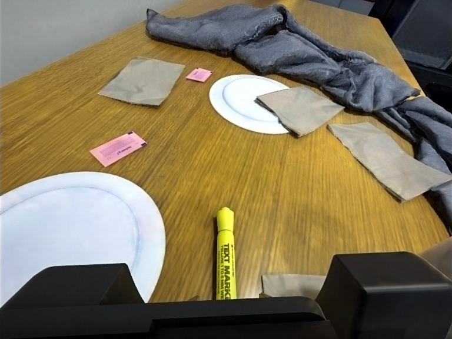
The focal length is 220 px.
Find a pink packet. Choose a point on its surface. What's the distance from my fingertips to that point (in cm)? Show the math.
Where the fingertips would meet: pixel (229, 299), depth ≈ 14.4 cm
Pink packet: pixel (120, 145), depth ≈ 28.3 cm
Forward = object depth - fingertip depth = 28.3 - 14.4 = 13.9 cm
Right of the fingertips ≈ -14.1 cm
Down from the fingertips ≈ -11.9 cm
Distance = sqrt(forward^2 + right^2 + down^2) = sqrt(13.9^2 + (-14.1)^2 + (-11.9)^2) = 23.1 cm
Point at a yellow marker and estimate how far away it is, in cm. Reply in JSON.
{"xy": [226, 279], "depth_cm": 18.6}
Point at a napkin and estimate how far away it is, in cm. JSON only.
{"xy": [150, 75], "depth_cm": 40.7}
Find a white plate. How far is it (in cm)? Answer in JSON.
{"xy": [237, 93], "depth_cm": 39.2}
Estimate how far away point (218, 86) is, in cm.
41.3
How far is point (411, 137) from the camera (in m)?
0.390
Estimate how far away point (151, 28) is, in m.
0.506
